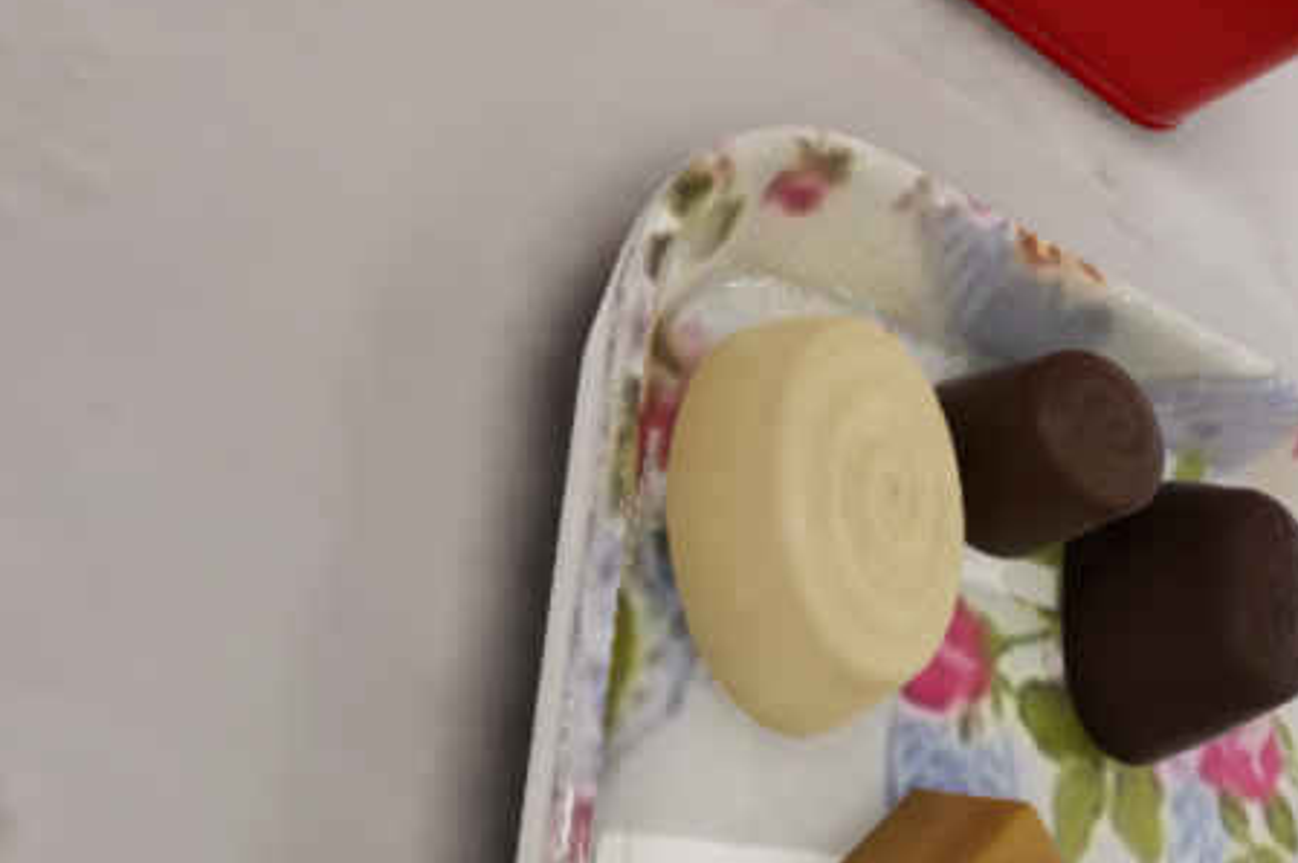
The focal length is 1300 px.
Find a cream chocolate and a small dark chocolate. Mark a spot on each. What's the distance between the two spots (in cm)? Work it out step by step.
Cream chocolate: pixel (824, 459), depth ≈ 10.8 cm
Small dark chocolate: pixel (1056, 479), depth ≈ 12.4 cm
Offset in the image plane ≈ 2.2 cm
Depth offset = 12.4 - 10.8 = 1.6 cm
Straight-line distance = sqrt(offset in the image plane^2 + depth offset^2) = sqrt(2.2^2 + 1.6^2) = 2.7 cm
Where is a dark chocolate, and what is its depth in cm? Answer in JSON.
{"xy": [1151, 658], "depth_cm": 13.5}
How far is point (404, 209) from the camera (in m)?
0.11
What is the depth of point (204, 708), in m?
0.09
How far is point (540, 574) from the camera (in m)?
0.11
